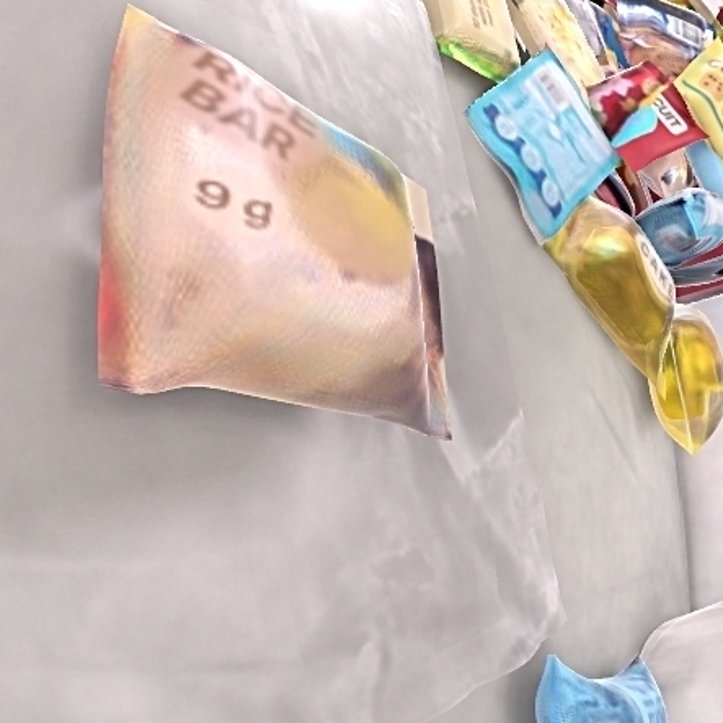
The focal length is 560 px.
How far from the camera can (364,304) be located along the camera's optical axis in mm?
96

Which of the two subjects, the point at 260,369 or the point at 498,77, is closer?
the point at 260,369

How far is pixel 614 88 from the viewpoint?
0.829 feet

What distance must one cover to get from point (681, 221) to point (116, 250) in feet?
0.865

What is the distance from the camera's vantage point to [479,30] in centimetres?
19.7

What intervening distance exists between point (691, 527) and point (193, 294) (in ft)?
1.161

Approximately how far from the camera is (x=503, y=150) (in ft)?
0.703

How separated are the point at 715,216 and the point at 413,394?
9.38 inches

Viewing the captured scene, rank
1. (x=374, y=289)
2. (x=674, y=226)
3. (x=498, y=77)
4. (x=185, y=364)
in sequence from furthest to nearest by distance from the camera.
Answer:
1. (x=674, y=226)
2. (x=498, y=77)
3. (x=374, y=289)
4. (x=185, y=364)

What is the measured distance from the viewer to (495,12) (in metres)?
0.211

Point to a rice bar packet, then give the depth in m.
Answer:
(203, 177), 0.080 m

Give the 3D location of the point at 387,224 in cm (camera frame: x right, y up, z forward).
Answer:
(0.5, 2.7, 10.7)

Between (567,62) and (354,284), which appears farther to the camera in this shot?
(567,62)

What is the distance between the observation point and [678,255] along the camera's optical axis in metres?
0.269

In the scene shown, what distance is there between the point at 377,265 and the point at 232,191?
0.103 feet

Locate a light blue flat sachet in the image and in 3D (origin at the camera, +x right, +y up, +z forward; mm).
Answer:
(527, 126), at (72, 103, 223)

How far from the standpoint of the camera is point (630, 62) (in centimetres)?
28.2

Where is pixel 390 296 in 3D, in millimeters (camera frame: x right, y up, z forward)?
(5, 12, 102)

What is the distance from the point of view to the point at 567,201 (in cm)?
23.4
